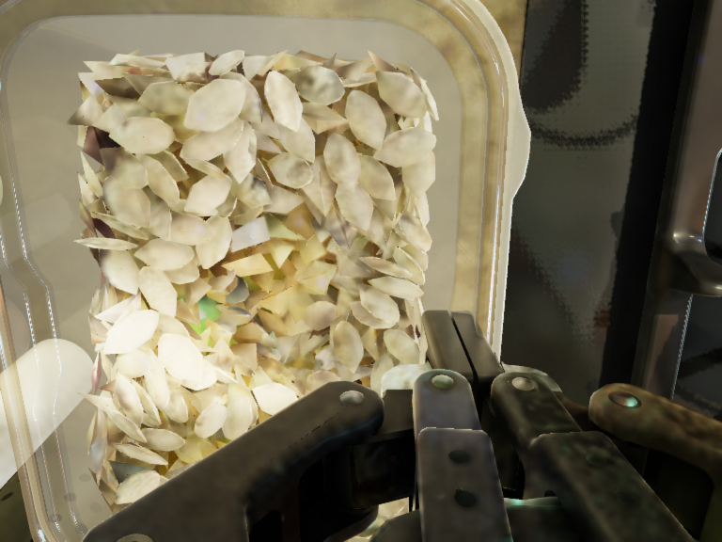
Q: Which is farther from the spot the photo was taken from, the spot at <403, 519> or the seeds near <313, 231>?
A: the seeds near <313, 231>
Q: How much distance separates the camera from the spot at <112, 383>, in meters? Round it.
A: 0.20 meters
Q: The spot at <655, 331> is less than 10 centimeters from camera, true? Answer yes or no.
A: no
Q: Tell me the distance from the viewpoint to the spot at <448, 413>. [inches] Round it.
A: 4 inches
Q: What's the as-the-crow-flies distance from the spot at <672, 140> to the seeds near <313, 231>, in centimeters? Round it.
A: 15 centimeters
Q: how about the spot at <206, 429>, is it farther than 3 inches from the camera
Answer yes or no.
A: yes
